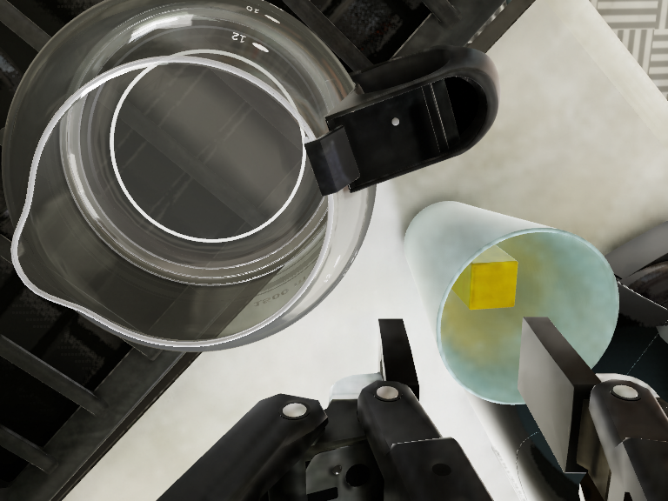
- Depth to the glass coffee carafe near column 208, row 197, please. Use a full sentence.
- The glass coffee carafe near column 208, row 197 appears at a camera distance of 33.6 cm.
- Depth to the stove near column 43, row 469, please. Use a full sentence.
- The stove near column 43, row 469 appears at a camera distance of 37.8 cm.
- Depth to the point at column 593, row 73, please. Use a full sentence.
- The point at column 593, row 73 appears at a camera distance of 38.3 cm.
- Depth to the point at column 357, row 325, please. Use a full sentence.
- The point at column 357, row 325 appears at a camera distance of 41.3 cm.
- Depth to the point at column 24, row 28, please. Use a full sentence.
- The point at column 24, row 28 appears at a camera distance of 30.2 cm.
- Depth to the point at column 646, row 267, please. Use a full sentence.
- The point at column 646, row 267 appears at a camera distance of 38.3 cm.
